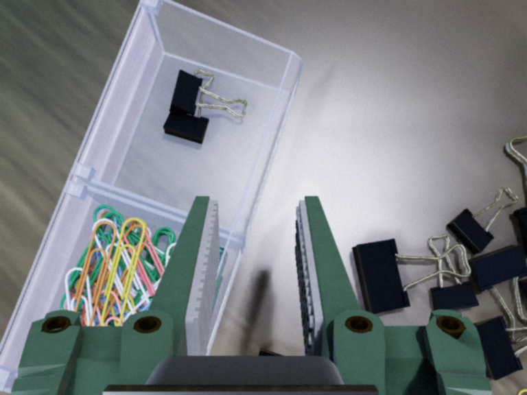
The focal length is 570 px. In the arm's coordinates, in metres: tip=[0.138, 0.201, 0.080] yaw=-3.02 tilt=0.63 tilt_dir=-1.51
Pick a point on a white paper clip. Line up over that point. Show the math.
White paper clip: at (90, 308)
Going straight down, the gripper lands at: (252, 251)
Error right in the picture ≈ -0.069 m
Error up in the picture ≈ -0.027 m
Picture right, in the arm's axes = (cos(yaw), sin(yaw)) = (cos(-3.02), sin(-3.02)) = (-0.993, -0.121)
Picture up, in the arm's axes = (-sin(yaw), cos(yaw)) = (0.121, -0.993)
Move = error right * picture right + error up * picture up = -0.069 * (-0.993, -0.121) + (-0.027) * (0.121, -0.993) = (0.065, 0.035) m
Goal = tip + move = (0.138, 0.201) + (0.065, 0.035) = (0.203, 0.236) m
Length of the move = sqrt(0.065^2 + 0.035^2) = 0.074 m
Already lined up (within 0.02 m)? 0.074 >= 0.02, so no
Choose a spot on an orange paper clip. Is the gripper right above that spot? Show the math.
Orange paper clip: at (102, 269)
Going straight down, the gripper lands at: (252, 251)
Error right in the picture ≈ -0.064 m
Error up in the picture ≈ -0.010 m
Picture right, in the arm's axes = (cos(yaw), sin(yaw)) = (cos(-3.02), sin(-3.02)) = (-0.993, -0.121)
Picture up, in the arm's axes = (-sin(yaw), cos(yaw)) = (0.121, -0.993)
Move = error right * picture right + error up * picture up = -0.064 * (-0.993, -0.121) + (-0.010) * (0.121, -0.993) = (0.062, 0.018) m
Goal = tip + move = (0.138, 0.201) + (0.062, 0.018) = (0.200, 0.219) m
Length of the move = sqrt(0.062^2 + 0.018^2) = 0.065 m
Lined up (within 0.02 m)? 0.065 >= 0.02, so no
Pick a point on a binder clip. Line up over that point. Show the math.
Binder clip: at (509, 268)
Going straight down, the gripper lands at: (252, 251)
Error right in the picture ≈ 0.121 m
Error up in the picture ≈ -0.009 m
Picture right, in the arm's axes = (cos(yaw), sin(yaw)) = (cos(-3.02), sin(-3.02)) = (-0.993, -0.121)
Picture up, in the arm's axes = (-sin(yaw), cos(yaw)) = (0.121, -0.993)
Move = error right * picture right + error up * picture up = 0.121 * (-0.993, -0.121) + (-0.009) * (0.121, -0.993) = (-0.121, -0.006) m
Goal = tip + move = (0.138, 0.201) + (-0.121, -0.006) = (0.017, 0.195) m
Length of the move = sqrt((-0.121)^2 + (-0.006)^2) = 0.121 m
Already lined up (within 0.02 m)? 0.121 >= 0.02, so no
